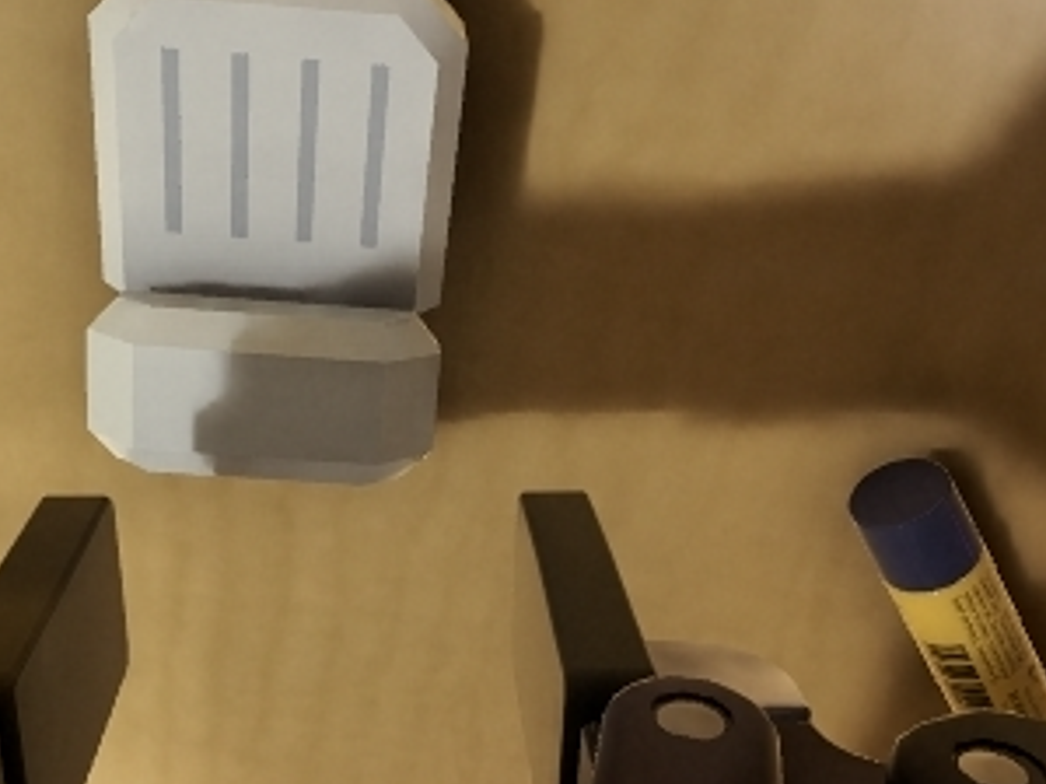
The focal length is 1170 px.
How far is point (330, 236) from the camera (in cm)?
14.4
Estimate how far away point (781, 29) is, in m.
0.151
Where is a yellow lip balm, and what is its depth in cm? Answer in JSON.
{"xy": [988, 642], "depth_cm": 18.6}
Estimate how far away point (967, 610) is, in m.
0.182
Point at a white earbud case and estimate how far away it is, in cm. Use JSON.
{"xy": [295, 323], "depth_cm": 14.0}
